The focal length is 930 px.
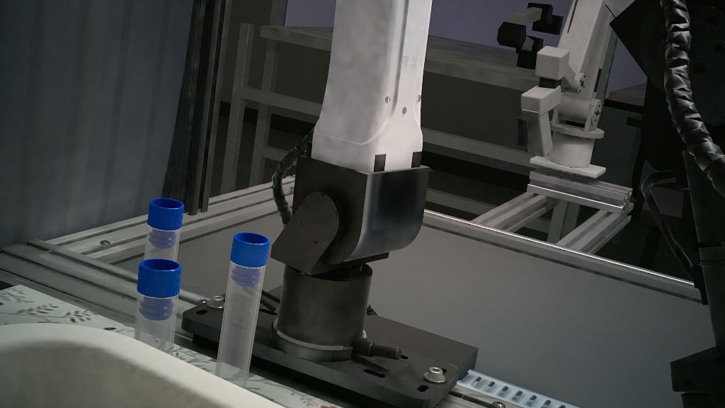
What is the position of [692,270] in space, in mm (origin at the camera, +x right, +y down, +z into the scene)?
(173, 35, 488)

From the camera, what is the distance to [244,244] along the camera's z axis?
0.390 meters

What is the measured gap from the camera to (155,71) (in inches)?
36.57

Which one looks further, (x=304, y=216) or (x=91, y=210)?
(x=91, y=210)

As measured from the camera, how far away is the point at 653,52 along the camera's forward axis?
0.461 metres

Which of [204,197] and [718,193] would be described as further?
[204,197]

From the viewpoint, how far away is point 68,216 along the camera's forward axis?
2.878 ft

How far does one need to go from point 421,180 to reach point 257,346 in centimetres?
16.5

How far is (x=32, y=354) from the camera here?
0.257m

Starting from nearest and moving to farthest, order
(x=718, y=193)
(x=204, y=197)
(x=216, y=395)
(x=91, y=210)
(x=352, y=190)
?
(x=216, y=395) → (x=718, y=193) → (x=352, y=190) → (x=91, y=210) → (x=204, y=197)

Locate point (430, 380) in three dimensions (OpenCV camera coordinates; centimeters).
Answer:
(4.6, 12.0, 63.5)

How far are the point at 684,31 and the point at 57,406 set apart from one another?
29.7 cm

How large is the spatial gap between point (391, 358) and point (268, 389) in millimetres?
86

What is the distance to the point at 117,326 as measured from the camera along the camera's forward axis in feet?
2.251

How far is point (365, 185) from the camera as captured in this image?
586 mm

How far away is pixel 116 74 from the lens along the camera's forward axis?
875 millimetres

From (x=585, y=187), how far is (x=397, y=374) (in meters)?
0.773
